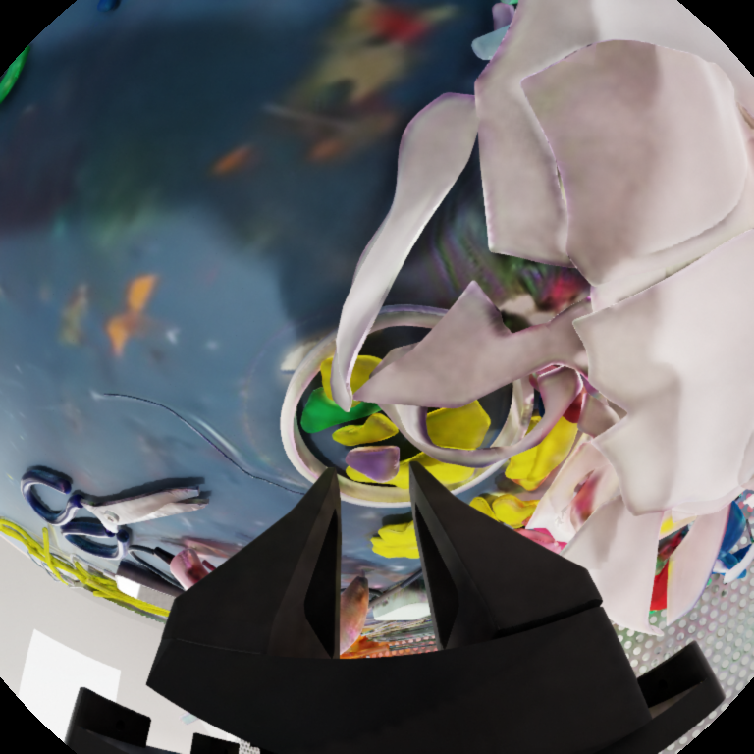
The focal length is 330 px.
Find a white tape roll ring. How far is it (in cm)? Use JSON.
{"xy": [289, 418], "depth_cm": 10.6}
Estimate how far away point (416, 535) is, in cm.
10.1
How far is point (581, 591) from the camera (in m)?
0.036
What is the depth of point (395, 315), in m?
0.092
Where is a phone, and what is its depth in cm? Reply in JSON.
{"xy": [166, 594], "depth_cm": 20.4}
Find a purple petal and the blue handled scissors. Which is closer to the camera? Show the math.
Purple petal: pixel (383, 458), depth ≈ 11.1 cm
Blue handled scissors: pixel (164, 506), depth ≈ 13.9 cm
Comparison: 11.1 < 13.9
Answer: purple petal
